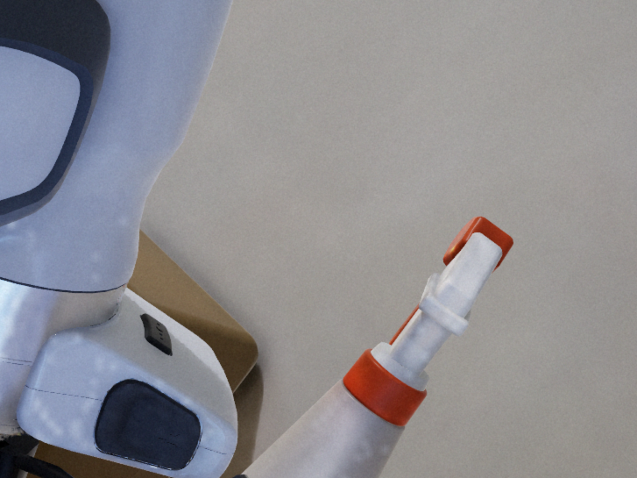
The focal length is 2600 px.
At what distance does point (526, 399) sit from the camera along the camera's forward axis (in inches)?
57.12

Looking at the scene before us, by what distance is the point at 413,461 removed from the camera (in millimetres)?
1478

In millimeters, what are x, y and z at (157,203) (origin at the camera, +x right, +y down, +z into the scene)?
(-99, -21, 1596)

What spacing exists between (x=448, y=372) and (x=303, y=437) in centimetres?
43.7

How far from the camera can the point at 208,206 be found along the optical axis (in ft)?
5.176

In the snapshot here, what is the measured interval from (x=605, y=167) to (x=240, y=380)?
250 mm

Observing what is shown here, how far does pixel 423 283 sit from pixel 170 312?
5.95 inches

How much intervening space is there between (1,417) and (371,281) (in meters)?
0.802

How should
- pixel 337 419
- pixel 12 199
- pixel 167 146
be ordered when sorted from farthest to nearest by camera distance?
pixel 337 419
pixel 167 146
pixel 12 199

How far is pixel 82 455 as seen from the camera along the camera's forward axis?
4.780 feet

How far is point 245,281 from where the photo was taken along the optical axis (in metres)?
1.555

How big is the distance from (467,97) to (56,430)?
0.805 meters

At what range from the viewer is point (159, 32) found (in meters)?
0.692

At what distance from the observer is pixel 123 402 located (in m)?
0.731

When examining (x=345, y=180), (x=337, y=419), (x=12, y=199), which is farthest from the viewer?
(x=345, y=180)

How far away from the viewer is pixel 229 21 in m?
1.596

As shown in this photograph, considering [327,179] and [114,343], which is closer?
[114,343]

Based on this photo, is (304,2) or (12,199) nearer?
(12,199)

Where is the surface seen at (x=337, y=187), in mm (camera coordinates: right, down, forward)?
(11, -30, 1536)

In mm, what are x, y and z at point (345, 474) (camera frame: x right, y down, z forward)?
(11, 94, 1043)

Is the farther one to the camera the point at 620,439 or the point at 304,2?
the point at 304,2

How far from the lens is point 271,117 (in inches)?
61.73

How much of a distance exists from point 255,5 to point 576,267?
0.278 m
